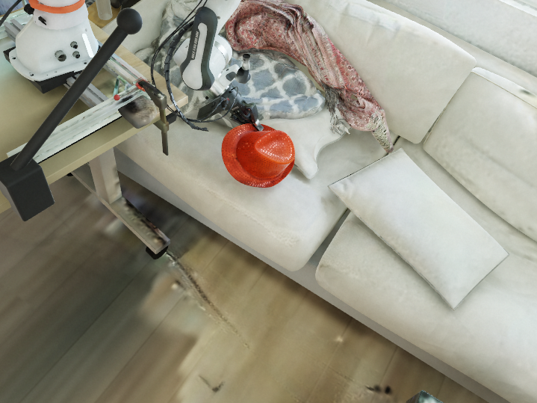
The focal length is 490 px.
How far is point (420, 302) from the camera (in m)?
1.463
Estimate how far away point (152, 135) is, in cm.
169.1
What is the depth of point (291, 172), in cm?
169.2
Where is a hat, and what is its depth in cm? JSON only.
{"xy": [247, 155], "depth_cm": 147.4}
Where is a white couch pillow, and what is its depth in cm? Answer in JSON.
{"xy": [385, 188], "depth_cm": 161.0}
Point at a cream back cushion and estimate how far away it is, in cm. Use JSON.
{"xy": [410, 92], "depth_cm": 172.1}
